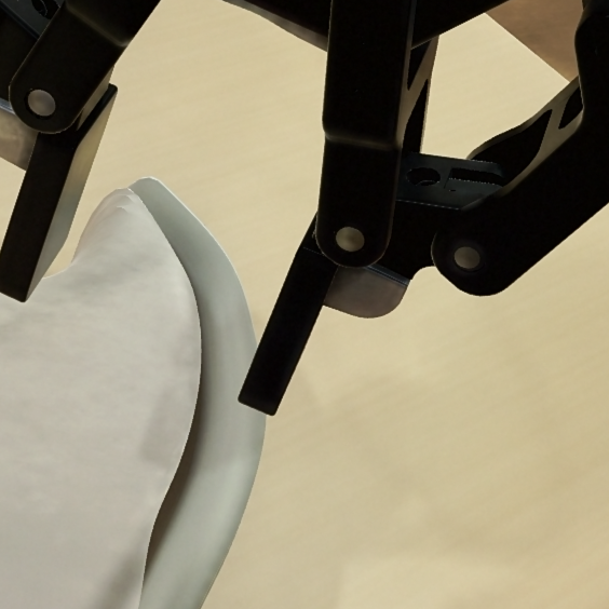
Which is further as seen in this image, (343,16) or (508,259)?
(508,259)

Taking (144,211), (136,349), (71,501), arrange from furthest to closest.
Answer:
(144,211), (136,349), (71,501)

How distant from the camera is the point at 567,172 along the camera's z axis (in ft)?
0.98

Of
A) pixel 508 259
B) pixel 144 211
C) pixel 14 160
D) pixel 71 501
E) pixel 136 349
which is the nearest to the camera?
pixel 508 259

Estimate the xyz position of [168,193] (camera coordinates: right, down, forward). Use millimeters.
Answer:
(-34, -28, 498)

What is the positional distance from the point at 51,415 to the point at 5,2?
0.12 m

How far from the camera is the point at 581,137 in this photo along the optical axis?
0.970 ft

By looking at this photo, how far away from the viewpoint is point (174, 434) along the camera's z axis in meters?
0.42

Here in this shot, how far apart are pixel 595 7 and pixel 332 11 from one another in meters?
0.04

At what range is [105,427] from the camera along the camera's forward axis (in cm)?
41.8

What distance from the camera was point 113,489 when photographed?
40.7 cm

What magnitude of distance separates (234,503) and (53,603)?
0.05 meters

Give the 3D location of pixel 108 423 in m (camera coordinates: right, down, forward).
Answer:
(-0.042, 0.025, 0.419)

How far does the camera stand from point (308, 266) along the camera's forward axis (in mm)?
326

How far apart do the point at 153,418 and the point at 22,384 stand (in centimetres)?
2.9

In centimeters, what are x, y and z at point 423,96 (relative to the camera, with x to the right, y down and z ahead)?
(2.0, -3.4, 32.5)

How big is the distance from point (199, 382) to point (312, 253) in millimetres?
110

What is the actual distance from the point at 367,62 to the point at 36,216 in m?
0.07

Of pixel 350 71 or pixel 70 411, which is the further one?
pixel 70 411

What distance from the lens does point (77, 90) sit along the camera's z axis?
31.5 centimetres

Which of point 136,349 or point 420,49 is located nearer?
point 420,49

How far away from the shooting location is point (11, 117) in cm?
32.8

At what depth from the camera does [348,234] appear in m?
0.32
